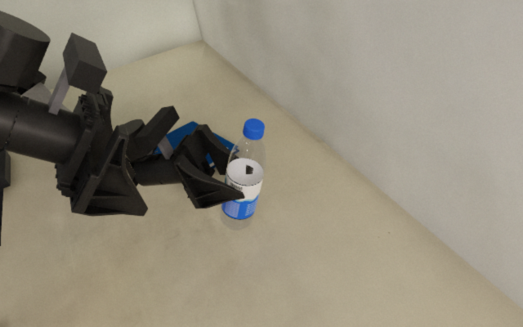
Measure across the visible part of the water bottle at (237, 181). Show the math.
True size: about 6.0 cm
Edges: (224, 178), (260, 187)
Apparent size = sqrt((260 - 224)^2 + (187 - 178)^2) = 37 px
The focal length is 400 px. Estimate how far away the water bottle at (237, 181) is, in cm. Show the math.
Depth = focal length * true size / apparent size = 400 * 6.0 / 37 = 64.9 cm
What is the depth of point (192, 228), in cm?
75.9
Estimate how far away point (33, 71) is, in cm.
37.2
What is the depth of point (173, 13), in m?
1.42
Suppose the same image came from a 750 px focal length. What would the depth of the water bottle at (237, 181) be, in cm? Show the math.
Depth = focal length * true size / apparent size = 750 * 6.0 / 37 = 121.6 cm
